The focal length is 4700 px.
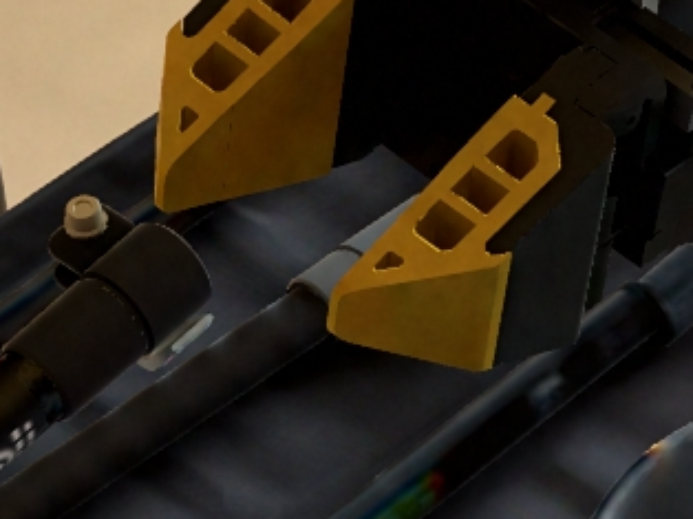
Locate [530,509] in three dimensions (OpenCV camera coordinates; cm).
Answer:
(4.7, 6.4, 119.6)

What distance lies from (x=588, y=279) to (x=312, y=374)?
199 mm

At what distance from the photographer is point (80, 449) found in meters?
1.183

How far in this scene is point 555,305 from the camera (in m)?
1.040

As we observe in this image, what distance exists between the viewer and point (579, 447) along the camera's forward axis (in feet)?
3.982

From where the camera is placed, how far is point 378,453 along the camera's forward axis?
3.970 ft

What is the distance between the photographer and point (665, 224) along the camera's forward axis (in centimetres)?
105.8

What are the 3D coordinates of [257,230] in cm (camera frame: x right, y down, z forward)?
(-2.4, -0.8, 127.3)

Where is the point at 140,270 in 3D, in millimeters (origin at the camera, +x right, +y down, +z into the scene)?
(-42, 2, 959)

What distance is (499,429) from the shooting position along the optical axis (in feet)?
3.924

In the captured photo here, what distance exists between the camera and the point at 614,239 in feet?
3.532

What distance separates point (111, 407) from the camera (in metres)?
1.220

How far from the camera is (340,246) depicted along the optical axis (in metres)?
1.241
